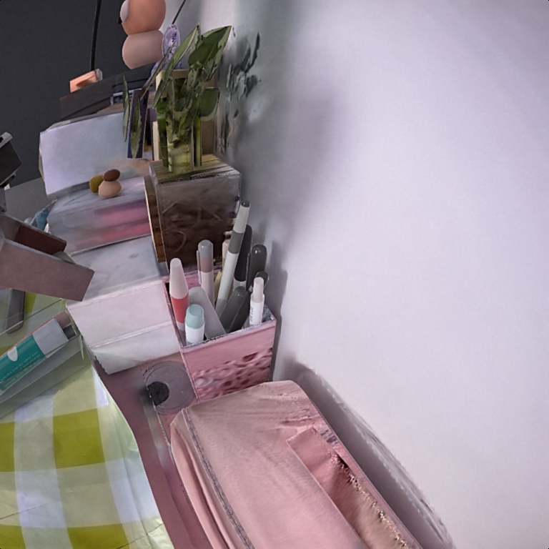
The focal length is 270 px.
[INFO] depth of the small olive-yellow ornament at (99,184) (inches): 8
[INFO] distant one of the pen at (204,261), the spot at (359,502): pen at (204,261)
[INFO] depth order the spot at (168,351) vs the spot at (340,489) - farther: spot at (168,351)
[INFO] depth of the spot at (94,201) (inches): 8
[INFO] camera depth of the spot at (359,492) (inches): 3
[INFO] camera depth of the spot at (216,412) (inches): 5
